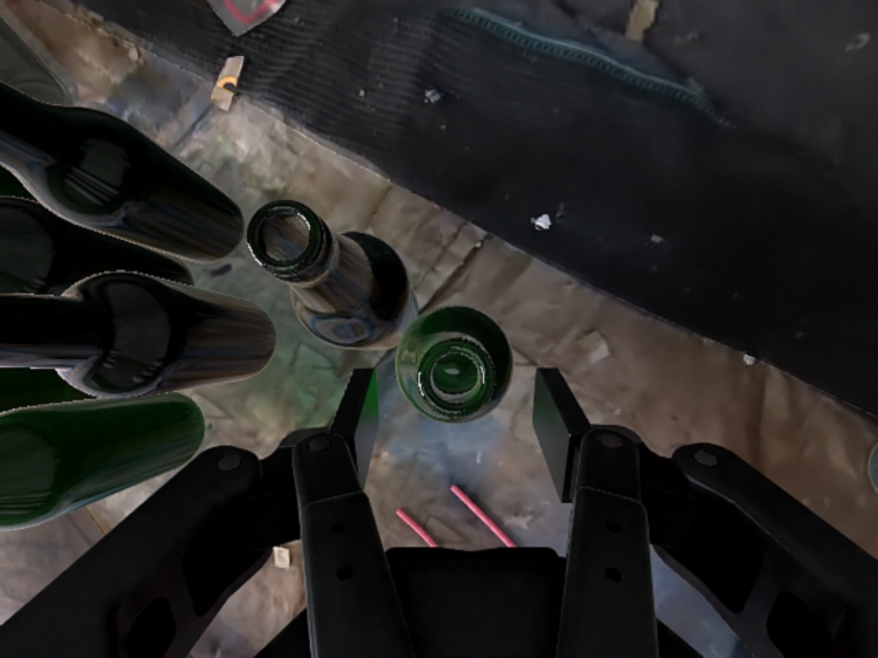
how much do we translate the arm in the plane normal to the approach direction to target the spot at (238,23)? 8 inches left, 7 inches up
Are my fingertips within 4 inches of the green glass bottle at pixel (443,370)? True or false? false
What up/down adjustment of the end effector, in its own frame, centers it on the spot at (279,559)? 10 inches down
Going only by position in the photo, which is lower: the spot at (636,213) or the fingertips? the fingertips
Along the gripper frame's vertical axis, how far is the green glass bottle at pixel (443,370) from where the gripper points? 4 inches down
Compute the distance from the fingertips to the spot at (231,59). 17 inches
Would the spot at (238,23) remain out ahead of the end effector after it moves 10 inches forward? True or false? true
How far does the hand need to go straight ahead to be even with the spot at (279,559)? 6 inches
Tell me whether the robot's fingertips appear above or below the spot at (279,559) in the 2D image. above
